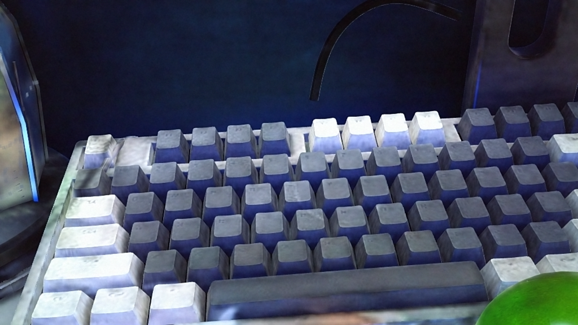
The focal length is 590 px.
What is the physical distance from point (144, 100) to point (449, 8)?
0.20m

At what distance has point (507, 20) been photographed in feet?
1.04

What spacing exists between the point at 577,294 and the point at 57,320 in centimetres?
19.2

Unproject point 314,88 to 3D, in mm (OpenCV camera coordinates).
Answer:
(16, -46, 369)

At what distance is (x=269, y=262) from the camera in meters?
0.27

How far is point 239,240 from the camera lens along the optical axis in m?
0.27

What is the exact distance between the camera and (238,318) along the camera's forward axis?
0.24 metres

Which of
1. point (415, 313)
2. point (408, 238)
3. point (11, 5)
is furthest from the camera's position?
point (11, 5)

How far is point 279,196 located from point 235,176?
2.4 centimetres

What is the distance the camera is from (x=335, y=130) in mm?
321

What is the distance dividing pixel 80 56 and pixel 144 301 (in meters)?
0.19

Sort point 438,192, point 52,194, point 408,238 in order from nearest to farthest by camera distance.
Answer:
point 408,238
point 438,192
point 52,194

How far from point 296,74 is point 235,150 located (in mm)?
90

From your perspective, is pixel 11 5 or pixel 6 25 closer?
pixel 6 25

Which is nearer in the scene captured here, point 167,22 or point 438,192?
point 438,192

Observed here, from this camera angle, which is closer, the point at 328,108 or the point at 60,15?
the point at 60,15

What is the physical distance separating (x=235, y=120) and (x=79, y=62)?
106 millimetres

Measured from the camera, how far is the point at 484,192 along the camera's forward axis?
0.940 ft

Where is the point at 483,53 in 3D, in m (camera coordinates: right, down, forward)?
(0.107, -0.060, 0.326)

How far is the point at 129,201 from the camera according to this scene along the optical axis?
0.943 ft

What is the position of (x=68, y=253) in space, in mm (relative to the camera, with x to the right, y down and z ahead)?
(-100, 41, 267)

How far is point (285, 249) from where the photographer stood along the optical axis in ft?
0.85

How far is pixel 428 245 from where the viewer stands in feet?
0.85
